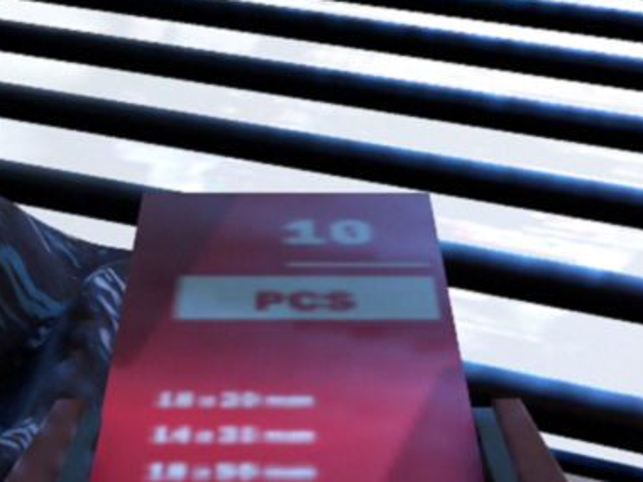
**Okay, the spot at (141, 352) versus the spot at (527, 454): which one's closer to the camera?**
The spot at (527, 454).

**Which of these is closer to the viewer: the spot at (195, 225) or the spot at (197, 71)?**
The spot at (195, 225).

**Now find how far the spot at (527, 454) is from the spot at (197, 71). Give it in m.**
About 0.320 m.

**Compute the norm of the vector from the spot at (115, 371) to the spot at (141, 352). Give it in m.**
About 0.006 m.

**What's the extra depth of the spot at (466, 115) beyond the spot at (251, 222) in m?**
About 0.215 m.

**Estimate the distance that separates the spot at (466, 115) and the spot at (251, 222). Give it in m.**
About 0.228 m.

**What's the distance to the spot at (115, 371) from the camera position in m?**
About 0.186 m.

